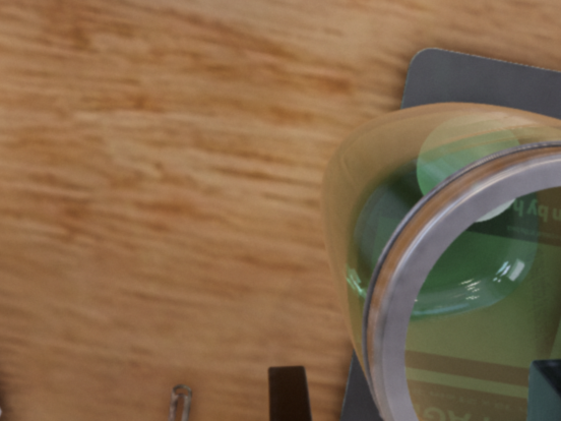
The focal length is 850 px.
Q: I want to know how far the surface at (248,309) is from the camera. In inches, please.
A: roughly 14.3 inches
Q: Tell me the distance from the camera to the paper clip @ (175,399). In inches, please.
A: roughly 14.4 inches
Q: Quick one: depth of the surface at (257,94) in inches?
A: roughly 13.6 inches
Q: what depth is the surface at (502,18) at
In inches, please.
A: roughly 13.5 inches
